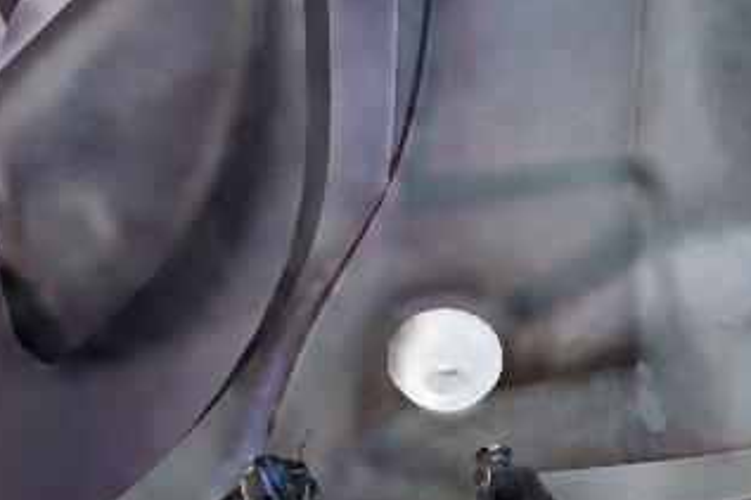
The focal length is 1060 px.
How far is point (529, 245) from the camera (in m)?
0.103
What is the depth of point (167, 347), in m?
0.126
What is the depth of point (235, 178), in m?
0.136
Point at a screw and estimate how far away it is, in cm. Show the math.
Position in the image: (451, 366)
Opposite edges: (389, 359), (502, 359)
Apparent span = 502 - 389 = 113 px
True span ≈ 1.1 cm
Distance from the camera = focal length × true span / apparent span = 1060 × 1.1 / 113 = 10.3 cm
